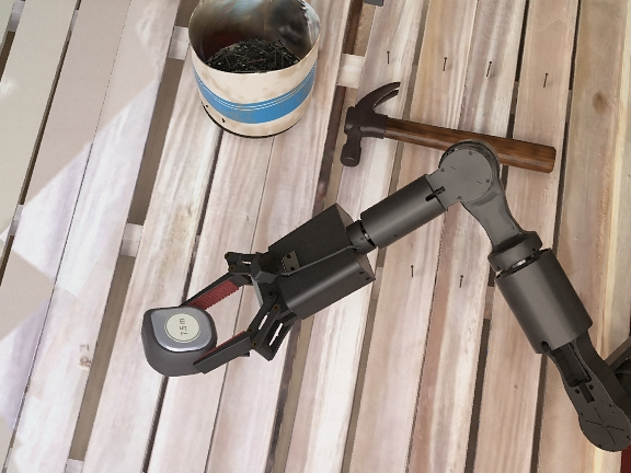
Q: Between the surface at (416, 148) and the surface at (280, 263), which is further from where the shot was taken?
A: the surface at (416, 148) B: the surface at (280, 263)
A: A
Q: The wooden plank at (72, 327) closer than 4 metres to the lens?
A: No B: Yes
A: B
Q: Calculate the distance from the surface at (285, 127) to the wooden plank at (72, 327).
A: 1.4 metres B: 0.7 metres C: 0.4 metres
A: C
